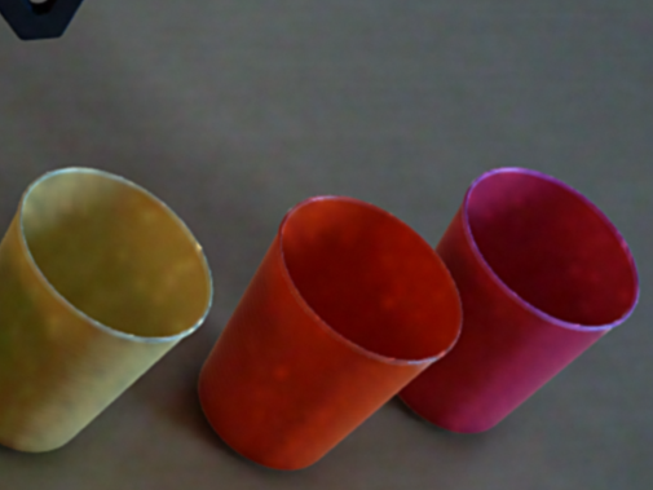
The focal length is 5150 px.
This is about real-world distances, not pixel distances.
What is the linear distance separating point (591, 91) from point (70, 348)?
42.2 centimetres

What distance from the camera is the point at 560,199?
193.1 cm

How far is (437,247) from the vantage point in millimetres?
1908

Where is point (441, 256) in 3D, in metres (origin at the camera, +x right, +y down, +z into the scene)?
(0.042, 0.004, 1.898)

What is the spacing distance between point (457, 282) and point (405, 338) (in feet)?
0.106

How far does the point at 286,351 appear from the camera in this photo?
5.977 ft

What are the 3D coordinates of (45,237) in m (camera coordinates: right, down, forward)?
(-0.099, -0.003, 1.810)

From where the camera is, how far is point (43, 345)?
1.760 m

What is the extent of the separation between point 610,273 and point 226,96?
0.568 feet

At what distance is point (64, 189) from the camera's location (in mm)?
1795

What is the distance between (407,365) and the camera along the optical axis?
1815 millimetres

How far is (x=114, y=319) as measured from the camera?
1824 millimetres

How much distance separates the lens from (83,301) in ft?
5.998

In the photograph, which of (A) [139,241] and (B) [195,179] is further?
(B) [195,179]

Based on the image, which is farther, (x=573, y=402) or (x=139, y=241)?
(x=573, y=402)

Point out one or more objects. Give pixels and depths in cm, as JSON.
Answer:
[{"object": "pale yellow plastic cup", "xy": [100, 325], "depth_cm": 174.4}, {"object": "red-orange plastic cup", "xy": [383, 292], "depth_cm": 187.7}, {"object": "reddish-pink plastic cup", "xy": [519, 232], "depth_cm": 194.0}]

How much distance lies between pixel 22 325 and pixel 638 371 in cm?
34.1
